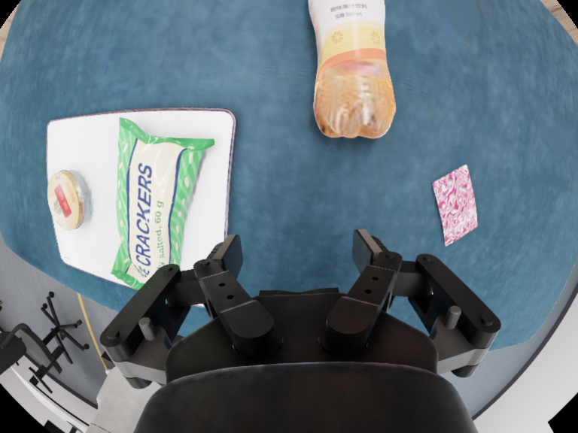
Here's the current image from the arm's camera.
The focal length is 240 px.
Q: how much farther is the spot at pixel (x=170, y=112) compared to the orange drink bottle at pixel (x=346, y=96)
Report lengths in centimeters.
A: 5.5 centimeters
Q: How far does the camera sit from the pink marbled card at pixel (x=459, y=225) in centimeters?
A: 23.0 centimeters
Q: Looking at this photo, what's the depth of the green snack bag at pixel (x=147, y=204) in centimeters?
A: 18.4 centimeters
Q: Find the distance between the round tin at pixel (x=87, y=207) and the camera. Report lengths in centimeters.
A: 21.6 centimeters
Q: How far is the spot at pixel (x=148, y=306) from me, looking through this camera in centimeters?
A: 7.5 centimeters
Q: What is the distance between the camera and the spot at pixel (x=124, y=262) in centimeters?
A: 22.3 centimeters
